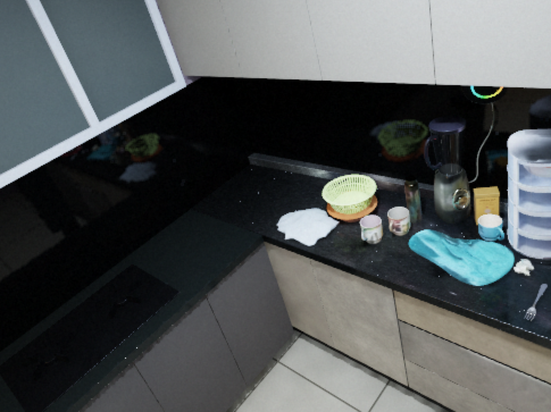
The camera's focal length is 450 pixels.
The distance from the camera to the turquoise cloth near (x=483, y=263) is 1.70 metres.
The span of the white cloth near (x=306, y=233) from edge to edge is 0.24 metres.
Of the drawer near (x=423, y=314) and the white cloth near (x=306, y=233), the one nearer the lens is the drawer.
